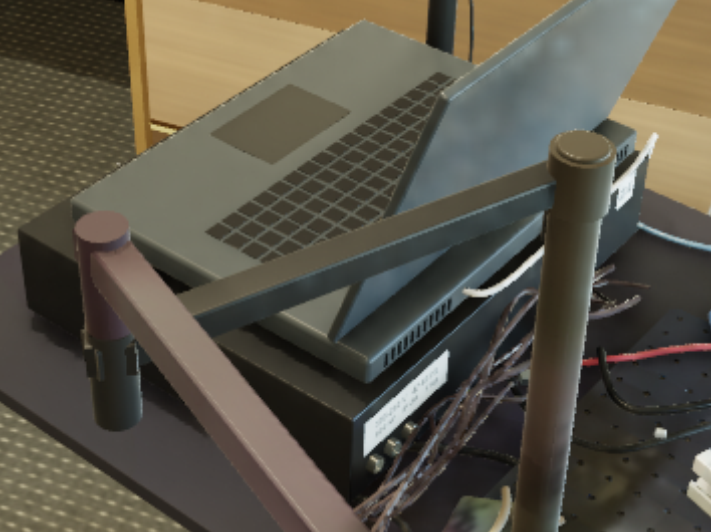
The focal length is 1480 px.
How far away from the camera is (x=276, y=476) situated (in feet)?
1.677

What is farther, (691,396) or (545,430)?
(691,396)

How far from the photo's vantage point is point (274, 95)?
133.6cm

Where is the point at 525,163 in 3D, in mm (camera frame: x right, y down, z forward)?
(135, -82, 1178)

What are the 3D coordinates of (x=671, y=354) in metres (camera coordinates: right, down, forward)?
(0.268, 0.075, 1.259)

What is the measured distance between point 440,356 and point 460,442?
7.1 cm

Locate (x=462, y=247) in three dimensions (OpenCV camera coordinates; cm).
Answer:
(8.5, -1.4, 116.9)

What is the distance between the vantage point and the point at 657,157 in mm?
1972

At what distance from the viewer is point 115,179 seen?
1.228m

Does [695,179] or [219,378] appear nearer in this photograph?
[219,378]

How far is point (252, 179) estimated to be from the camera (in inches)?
48.56

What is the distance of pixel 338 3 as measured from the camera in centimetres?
202.2

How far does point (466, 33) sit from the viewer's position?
6.468 ft

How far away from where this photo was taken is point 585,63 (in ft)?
3.630

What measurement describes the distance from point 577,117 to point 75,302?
17.40 inches

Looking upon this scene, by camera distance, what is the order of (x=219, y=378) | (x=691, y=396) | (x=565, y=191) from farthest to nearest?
(x=691, y=396)
(x=565, y=191)
(x=219, y=378)

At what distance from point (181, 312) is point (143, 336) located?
0.059 ft

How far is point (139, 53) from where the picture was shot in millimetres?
2434

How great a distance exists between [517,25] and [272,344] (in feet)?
3.062

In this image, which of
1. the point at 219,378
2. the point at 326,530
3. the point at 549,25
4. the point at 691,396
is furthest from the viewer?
the point at 691,396

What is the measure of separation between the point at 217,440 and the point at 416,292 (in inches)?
23.30

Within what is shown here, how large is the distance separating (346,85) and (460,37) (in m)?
0.659
